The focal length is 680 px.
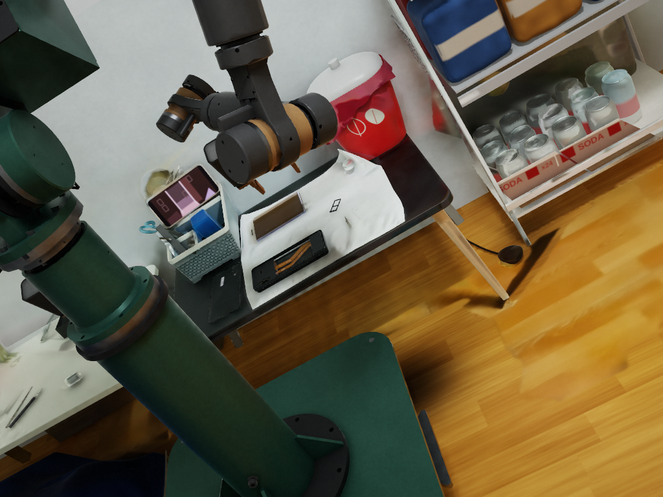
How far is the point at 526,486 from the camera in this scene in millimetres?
1194

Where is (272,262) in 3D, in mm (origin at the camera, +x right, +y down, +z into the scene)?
(-128, 30, 1491)

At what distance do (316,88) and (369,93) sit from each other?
4.80 inches

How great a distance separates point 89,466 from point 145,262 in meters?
0.54

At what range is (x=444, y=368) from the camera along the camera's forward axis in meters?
1.49

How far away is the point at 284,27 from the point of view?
158.4cm

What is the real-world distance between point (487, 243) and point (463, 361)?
1.226ft

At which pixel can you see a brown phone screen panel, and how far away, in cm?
(271, 225), 163.6 cm

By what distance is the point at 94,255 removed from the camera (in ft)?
2.80

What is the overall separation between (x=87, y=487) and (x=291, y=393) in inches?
25.68

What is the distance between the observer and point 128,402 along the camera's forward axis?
203.2cm

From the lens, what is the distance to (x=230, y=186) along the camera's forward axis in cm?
177.9

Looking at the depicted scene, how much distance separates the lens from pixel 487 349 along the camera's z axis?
1472mm

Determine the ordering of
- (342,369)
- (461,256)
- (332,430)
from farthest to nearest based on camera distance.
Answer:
1. (461,256)
2. (342,369)
3. (332,430)

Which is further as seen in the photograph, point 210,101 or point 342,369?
point 342,369

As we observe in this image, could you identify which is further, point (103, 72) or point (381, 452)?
point (103, 72)

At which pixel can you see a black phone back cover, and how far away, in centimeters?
(221, 289), 154.4 centimeters

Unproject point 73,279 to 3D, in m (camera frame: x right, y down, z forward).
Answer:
(-0.316, 0.038, 0.838)

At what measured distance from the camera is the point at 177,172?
1689mm
